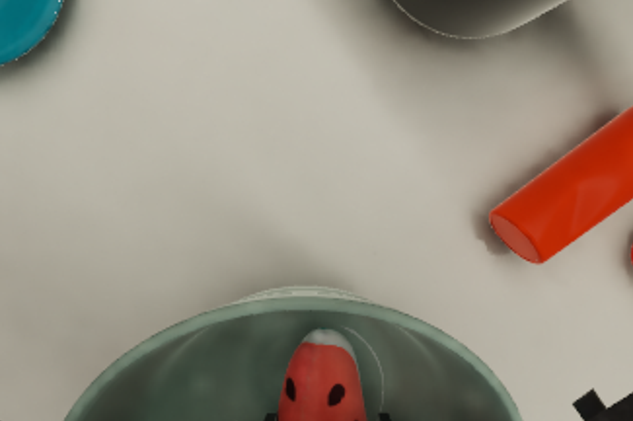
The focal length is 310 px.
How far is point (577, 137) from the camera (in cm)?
17.0
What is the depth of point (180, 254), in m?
0.17
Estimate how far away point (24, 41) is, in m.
0.13
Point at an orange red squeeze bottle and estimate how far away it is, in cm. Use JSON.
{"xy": [558, 205], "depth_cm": 14.4}
